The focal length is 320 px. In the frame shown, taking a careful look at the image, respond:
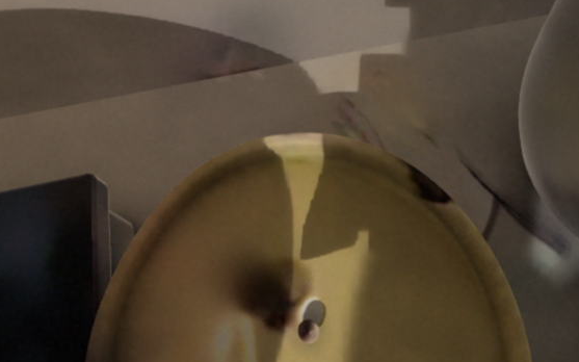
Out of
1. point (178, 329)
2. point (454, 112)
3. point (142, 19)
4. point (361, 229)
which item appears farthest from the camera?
point (454, 112)

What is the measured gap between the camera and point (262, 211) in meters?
0.17

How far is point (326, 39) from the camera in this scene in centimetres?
32.4

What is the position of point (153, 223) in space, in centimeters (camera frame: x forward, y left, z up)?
(16.7, 7.4, -2.3)

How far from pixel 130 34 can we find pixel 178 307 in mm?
229

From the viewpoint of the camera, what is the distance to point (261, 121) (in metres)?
0.31

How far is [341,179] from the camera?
0.605 ft

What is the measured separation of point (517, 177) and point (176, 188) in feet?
0.96

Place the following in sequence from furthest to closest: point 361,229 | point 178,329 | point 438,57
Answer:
point 438,57
point 361,229
point 178,329

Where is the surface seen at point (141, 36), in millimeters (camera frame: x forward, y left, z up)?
(269, 126, 122)

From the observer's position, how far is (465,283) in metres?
0.16

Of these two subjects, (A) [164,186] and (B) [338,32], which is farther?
(B) [338,32]

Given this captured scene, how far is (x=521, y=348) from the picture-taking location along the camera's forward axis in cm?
14.6

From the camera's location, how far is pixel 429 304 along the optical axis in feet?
0.52

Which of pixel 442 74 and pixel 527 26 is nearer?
pixel 442 74

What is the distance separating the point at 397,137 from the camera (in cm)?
30.7

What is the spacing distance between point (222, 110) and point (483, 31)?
11.81 inches

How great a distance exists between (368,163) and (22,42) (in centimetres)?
28.1

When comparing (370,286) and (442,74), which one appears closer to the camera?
(370,286)

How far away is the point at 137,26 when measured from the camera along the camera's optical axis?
259 millimetres

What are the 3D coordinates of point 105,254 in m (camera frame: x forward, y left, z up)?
(0.189, 0.114, -0.046)

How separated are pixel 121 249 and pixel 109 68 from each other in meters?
0.17

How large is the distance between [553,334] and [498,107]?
205 millimetres
